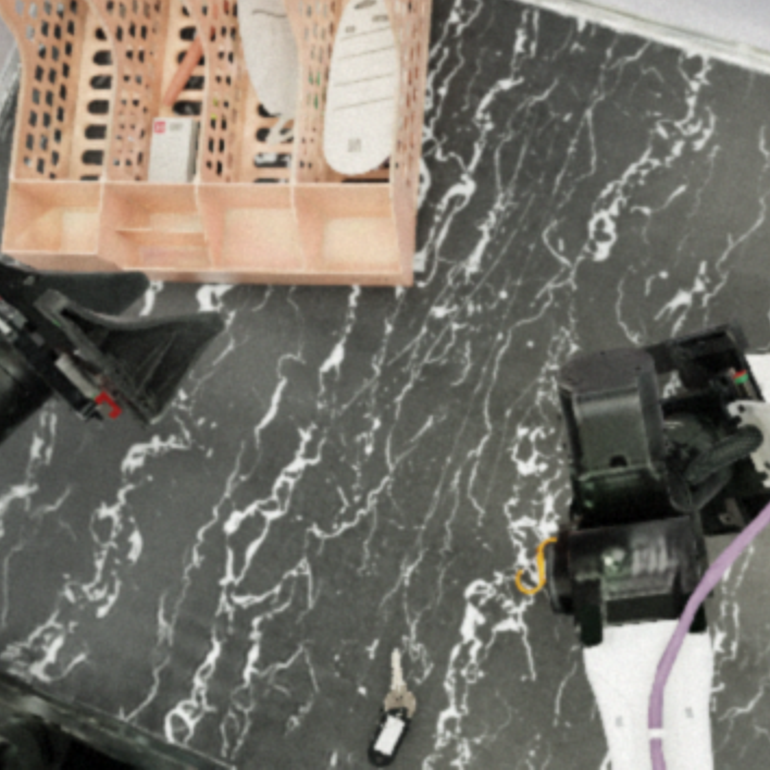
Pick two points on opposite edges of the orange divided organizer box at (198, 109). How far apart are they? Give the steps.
Actual size ≈ 34.7 cm
Opposite edges: (17, 109), (424, 109)
Apparent size = 424 − 17 = 407 px
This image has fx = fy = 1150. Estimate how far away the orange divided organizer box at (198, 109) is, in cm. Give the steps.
Distance from the camera = focal length × actual size / apparent size = 1150 × 34.7 / 407 = 98.0 cm
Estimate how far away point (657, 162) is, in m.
0.99
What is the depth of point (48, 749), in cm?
94.4
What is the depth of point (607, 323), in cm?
96.9
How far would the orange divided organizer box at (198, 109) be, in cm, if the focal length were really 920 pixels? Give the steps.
Distance from the camera = focal length × actual size / apparent size = 920 × 34.7 / 407 = 78.4 cm
